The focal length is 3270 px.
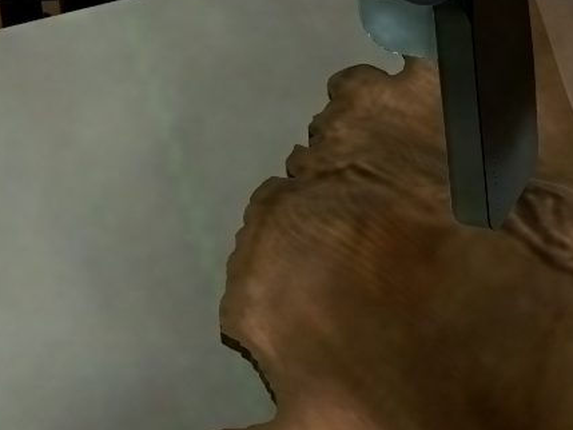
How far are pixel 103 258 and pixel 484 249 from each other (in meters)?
0.121

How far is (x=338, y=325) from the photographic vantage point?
61.2 cm

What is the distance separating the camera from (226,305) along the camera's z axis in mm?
603

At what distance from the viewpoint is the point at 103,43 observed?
78.5cm

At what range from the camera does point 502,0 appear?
473mm

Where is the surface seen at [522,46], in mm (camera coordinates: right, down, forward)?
(35, -25, 484)

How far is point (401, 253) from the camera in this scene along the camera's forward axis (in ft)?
2.029

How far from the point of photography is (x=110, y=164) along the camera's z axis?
0.739m

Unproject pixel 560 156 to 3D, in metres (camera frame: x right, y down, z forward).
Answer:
(0.055, -0.012, 0.657)

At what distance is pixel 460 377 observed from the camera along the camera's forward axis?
60.8cm

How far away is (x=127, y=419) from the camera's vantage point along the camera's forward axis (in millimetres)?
656

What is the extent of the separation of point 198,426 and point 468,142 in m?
0.191

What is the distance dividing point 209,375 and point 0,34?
0.158 m

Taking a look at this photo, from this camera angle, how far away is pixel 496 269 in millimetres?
611

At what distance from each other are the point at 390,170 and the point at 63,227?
11.3 centimetres

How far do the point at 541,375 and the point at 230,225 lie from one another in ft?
0.415

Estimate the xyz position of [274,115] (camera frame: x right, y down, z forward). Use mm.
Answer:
(-3, -23, 750)
